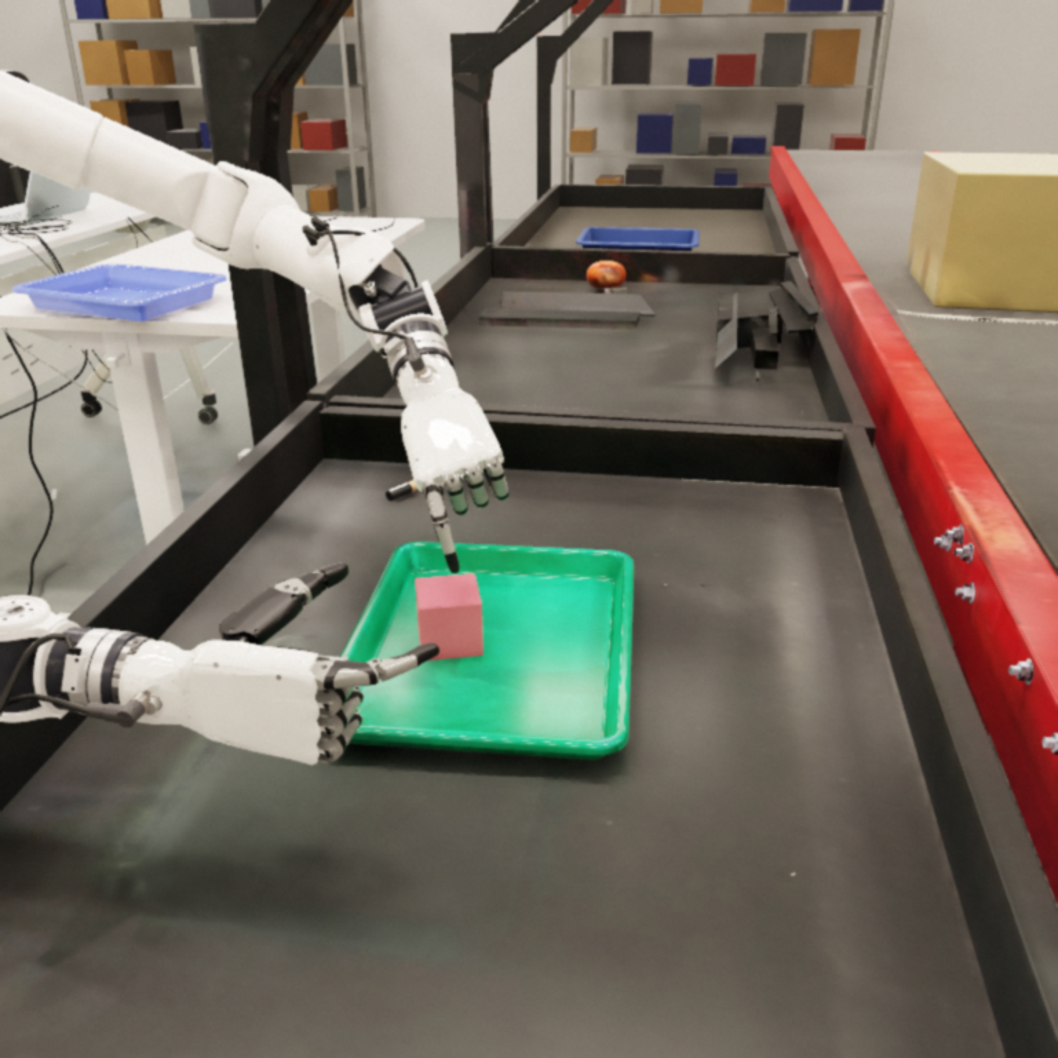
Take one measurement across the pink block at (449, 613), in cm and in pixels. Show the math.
True span ≈ 8.0 cm
Edge pixels: (446, 576), (453, 658)
Span in the image = √((453 − 446)² + (658 − 576)²) = 82 px
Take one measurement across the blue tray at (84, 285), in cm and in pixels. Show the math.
True span ≈ 33.6 cm
Edge pixels: (25, 282), (206, 300)
Span in the image = √((206 − 25)² + (300 − 282)²) = 182 px
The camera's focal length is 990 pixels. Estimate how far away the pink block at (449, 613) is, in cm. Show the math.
Distance = focal length × true span ÷ span in the image = 990 × 8.0 ÷ 82 = 96.6 cm
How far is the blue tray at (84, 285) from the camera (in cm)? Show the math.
Distance = focal length × true span ÷ span in the image = 990 × 33.6 ÷ 182 = 182.8 cm
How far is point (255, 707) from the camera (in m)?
0.630
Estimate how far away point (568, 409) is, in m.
1.357
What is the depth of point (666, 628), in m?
0.985
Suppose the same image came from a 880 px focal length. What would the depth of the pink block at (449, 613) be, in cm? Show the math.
Distance = focal length × true span ÷ span in the image = 880 × 8.0 ÷ 82 = 85.9 cm
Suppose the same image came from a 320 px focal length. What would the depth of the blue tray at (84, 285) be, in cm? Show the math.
Distance = focal length × true span ÷ span in the image = 320 × 33.6 ÷ 182 = 59.1 cm
